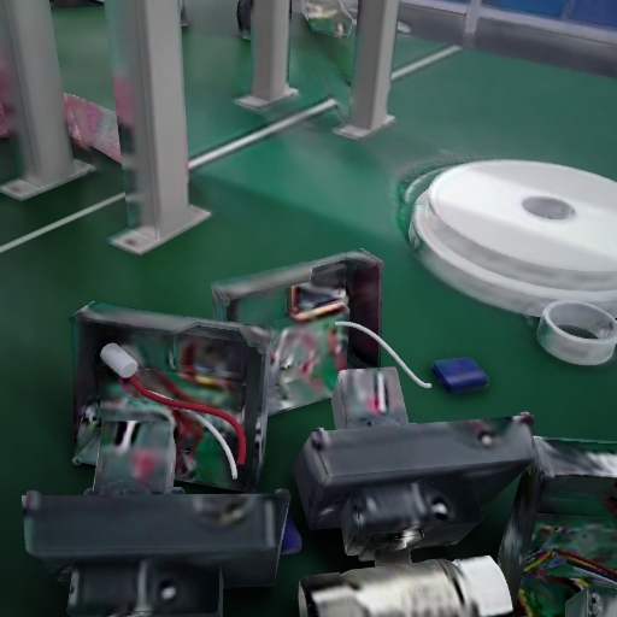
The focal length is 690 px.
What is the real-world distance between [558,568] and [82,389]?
0.769 feet

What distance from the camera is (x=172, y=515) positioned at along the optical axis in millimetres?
237

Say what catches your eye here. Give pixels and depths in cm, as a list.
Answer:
- valve assembly [411,493]: 27.9 cm
- small blue block [464,371]: 41.1 cm
- small white tape roll [592,321]: 46.0 cm

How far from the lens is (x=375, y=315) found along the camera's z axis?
39.1cm

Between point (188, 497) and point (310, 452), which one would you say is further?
point (310, 452)

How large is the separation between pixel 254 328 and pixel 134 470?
3.51 inches

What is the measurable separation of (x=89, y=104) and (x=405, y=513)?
22.84 inches

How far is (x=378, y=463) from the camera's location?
26.6cm

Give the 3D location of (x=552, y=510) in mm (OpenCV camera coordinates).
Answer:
(102, 84, 285)

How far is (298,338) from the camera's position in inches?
15.25

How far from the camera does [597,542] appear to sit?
29.2cm

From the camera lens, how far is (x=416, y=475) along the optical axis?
27.3 cm

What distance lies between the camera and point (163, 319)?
0.32 meters

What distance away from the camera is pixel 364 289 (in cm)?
39.4

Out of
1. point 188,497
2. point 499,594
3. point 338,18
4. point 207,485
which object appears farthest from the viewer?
point 338,18

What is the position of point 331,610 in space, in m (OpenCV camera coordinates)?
(0.009, 0.111, 0.252)

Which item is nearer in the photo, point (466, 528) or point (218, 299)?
point (466, 528)

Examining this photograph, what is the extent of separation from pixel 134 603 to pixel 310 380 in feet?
0.62
